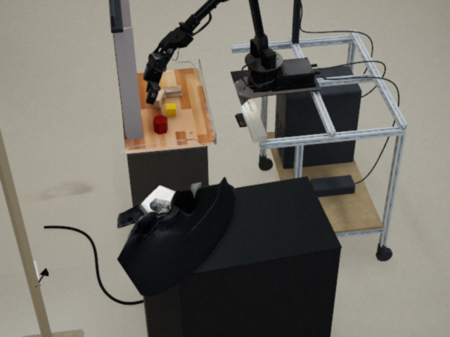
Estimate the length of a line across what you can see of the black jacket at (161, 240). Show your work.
Real size: about 35.4 cm
Opposite edges: (120, 264), (236, 198)
Apparent size = sqrt((236 - 120)^2 + (264 - 198)^2) = 133 px
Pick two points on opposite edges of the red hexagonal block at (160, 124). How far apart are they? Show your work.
Real size: about 5.4 cm
Opposite edges: (159, 115), (161, 133)
Apparent size = sqrt((161 - 159)^2 + (133 - 115)^2) = 18 px
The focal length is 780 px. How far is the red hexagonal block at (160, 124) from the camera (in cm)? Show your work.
Depth = focal length * real size / apparent size = 780 * 5.4 / 18 = 234.0 cm
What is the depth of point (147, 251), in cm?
188.7
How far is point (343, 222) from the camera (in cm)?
248.6
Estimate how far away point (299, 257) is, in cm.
192.1
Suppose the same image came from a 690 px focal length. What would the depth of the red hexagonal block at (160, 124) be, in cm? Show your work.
Depth = focal length * real size / apparent size = 690 * 5.4 / 18 = 207.0 cm
